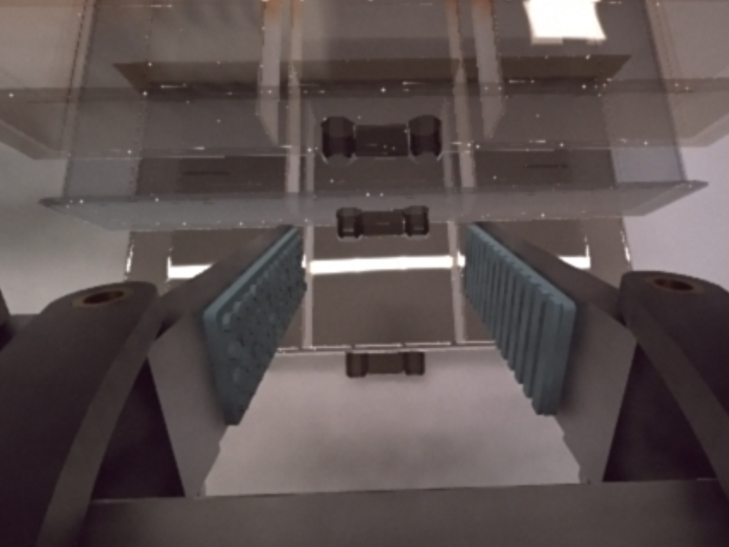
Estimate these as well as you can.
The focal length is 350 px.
Say which is more distant from the camera: the surface at (6, 156) or the surface at (486, 443).
=> It would be the surface at (6, 156).
How far does the surface at (707, 194) lie from the point of view of this shot?
=> 17.8 centimeters, roughly.
Seen from the camera, which is farther off, the surface at (192, 402) or the surface at (18, 180)?
=> It's the surface at (18, 180).
how far between the surface at (439, 484) and the surface at (707, 194)
=> Looks like 20.9 centimeters.
Which of these is closer to the viewer: the surface at (43, 256) or the surface at (439, 484)?
=> The closer one is the surface at (439, 484).
